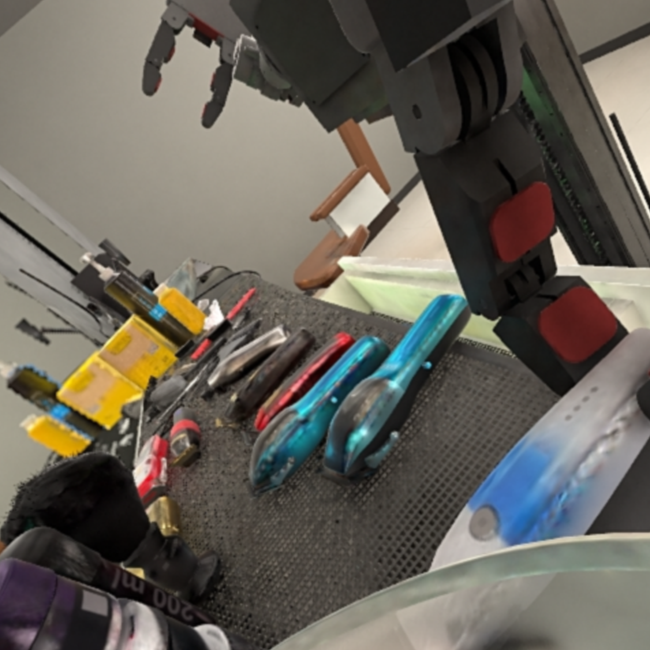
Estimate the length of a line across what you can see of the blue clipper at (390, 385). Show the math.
Actual size ≈ 17.1 cm
Edges: (333, 482), (445, 295)
Apparent size = √((445 - 333)² + (482 - 295)²) = 218 px
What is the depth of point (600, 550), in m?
0.08
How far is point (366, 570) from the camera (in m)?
0.27
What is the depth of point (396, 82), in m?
0.18
